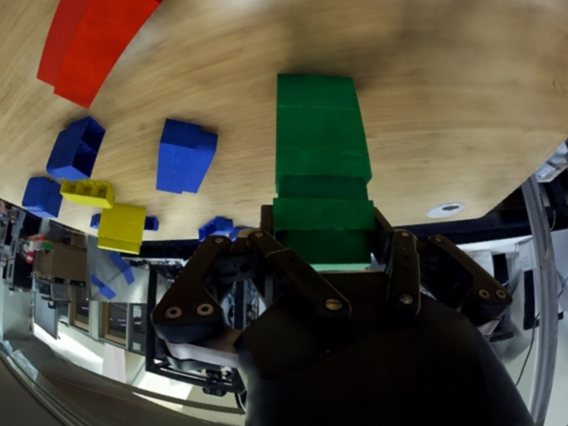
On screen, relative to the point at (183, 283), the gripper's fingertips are higher.
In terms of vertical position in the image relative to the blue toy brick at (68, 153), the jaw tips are further down.
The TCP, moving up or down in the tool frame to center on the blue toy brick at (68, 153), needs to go 4.3 cm up.
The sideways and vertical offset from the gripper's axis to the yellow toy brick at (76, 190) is 37.2 cm left and 4.2 cm down.
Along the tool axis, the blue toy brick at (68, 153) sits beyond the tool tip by 5.7 cm.
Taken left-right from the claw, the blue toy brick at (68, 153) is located 24.6 cm left.
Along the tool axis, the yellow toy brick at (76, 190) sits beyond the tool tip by 18.5 cm.
